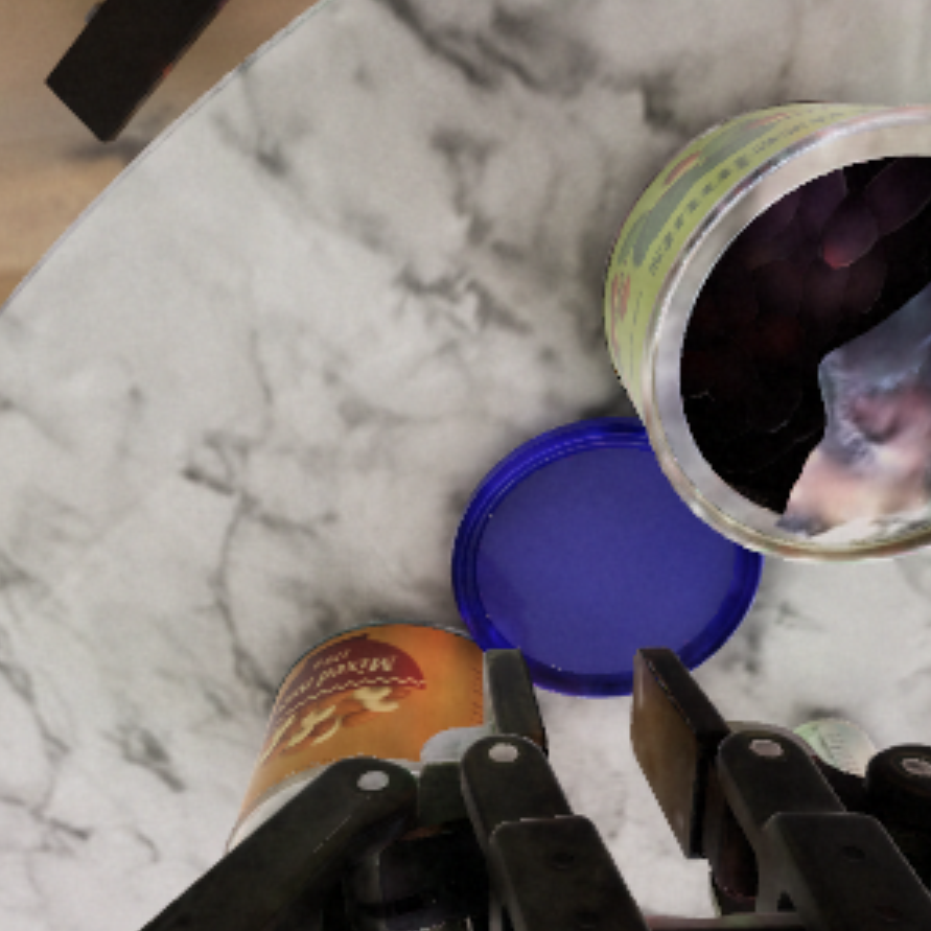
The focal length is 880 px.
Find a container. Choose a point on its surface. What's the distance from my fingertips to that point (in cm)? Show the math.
Where the fingertips would meet: pixel (576, 696), depth ≈ 16.9 cm
Container: pixel (822, 321), depth ≈ 18.4 cm
Ahead = object depth − fingertip depth = 18.4 − 16.9 = 1.5 cm
Right of the fingertips ≈ 5.5 cm
Down from the fingertips ≈ -7.5 cm
Distance = √(ahead² + right² + down²) = √(1.5² + 5.5² + (-7.5)²) = 9.4 cm
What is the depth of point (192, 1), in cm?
75.5
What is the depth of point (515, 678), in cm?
15.0
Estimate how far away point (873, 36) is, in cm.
18.8
